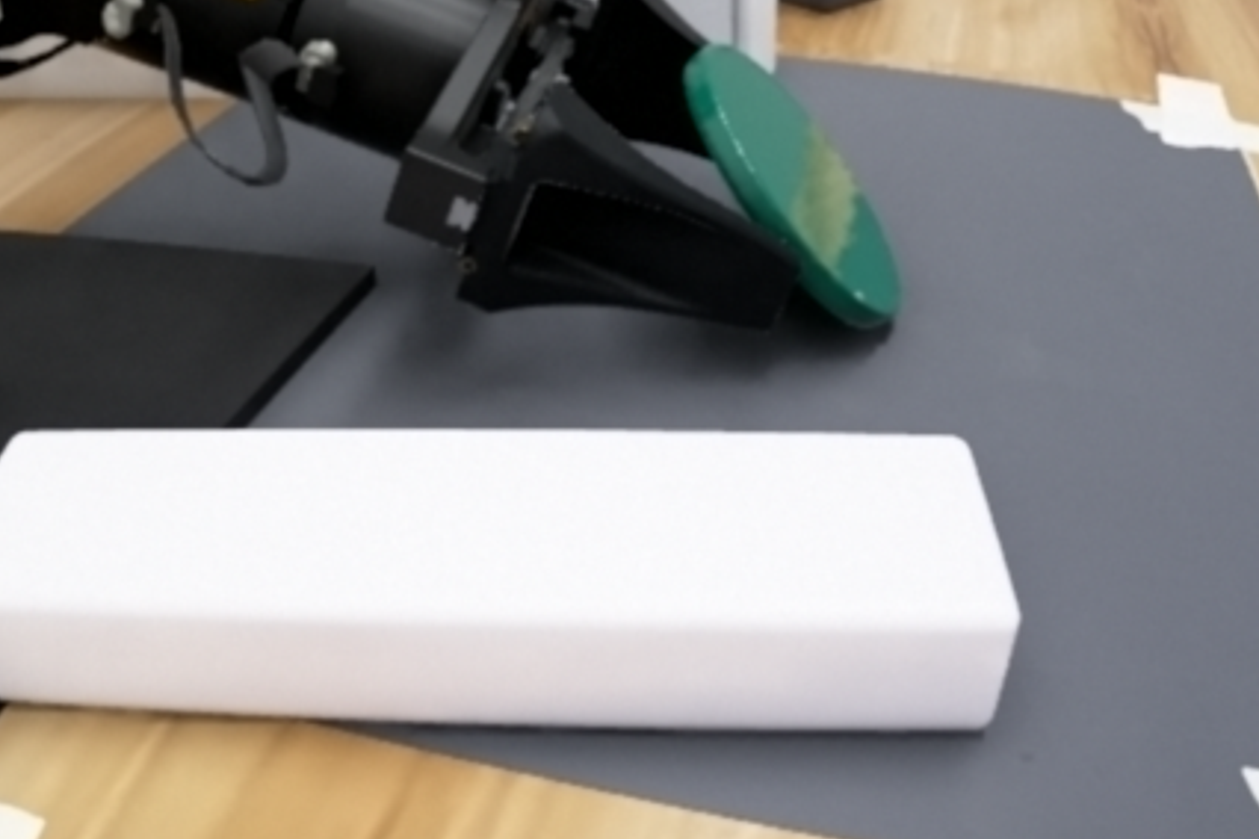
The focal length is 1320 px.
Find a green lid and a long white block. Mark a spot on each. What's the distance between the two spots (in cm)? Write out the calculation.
Green lid: at (761, 169), depth: about 30.2 cm
Long white block: at (332, 621), depth: about 22.5 cm
Difference in the image plane: about 13.7 cm
Depth difference = 30.2 - 22.5 = 7.7 cm
Total distance = sqrt(difference in the image plane^2 + depth difference^2) = sqrt(13.7^2 + 7.7^2) = 15.7 cm
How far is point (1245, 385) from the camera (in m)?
0.31
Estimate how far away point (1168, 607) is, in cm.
24.9
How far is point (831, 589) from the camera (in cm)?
21.7
